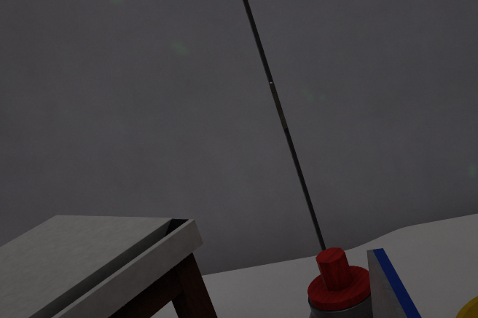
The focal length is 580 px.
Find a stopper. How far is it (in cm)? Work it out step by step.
Location: (334, 269)
Edge pixels: (339, 247), (339, 309)
Size in pixels = 309 − 247 = 62 px
Real size ≈ 3.5 cm
Depth = focal length × real size / size in pixels = 580 × 3.5 / 62 = 32.7 cm
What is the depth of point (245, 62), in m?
0.514
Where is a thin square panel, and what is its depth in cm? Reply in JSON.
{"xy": [384, 303], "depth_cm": 22.3}
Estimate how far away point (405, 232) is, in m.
0.514
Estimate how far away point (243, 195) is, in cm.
55.7
